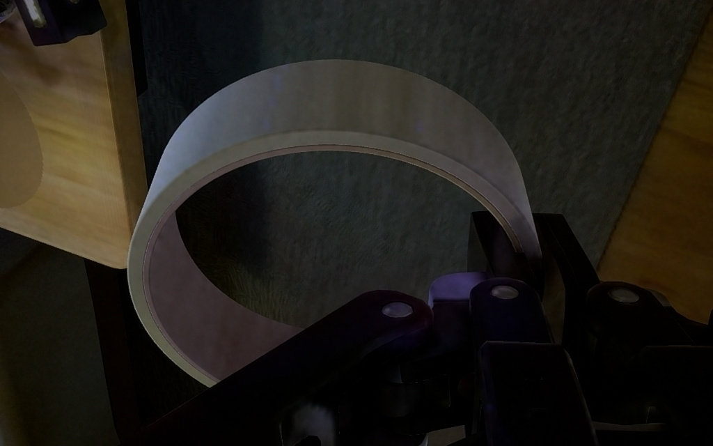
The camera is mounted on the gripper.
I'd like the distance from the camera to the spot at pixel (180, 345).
16.5 cm.

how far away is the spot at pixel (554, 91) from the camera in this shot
110.1 cm.

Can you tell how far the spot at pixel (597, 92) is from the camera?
107.7 cm.

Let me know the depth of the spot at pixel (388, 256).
142.0 cm.

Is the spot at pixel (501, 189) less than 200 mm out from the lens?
Yes.

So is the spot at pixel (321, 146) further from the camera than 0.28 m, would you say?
No.

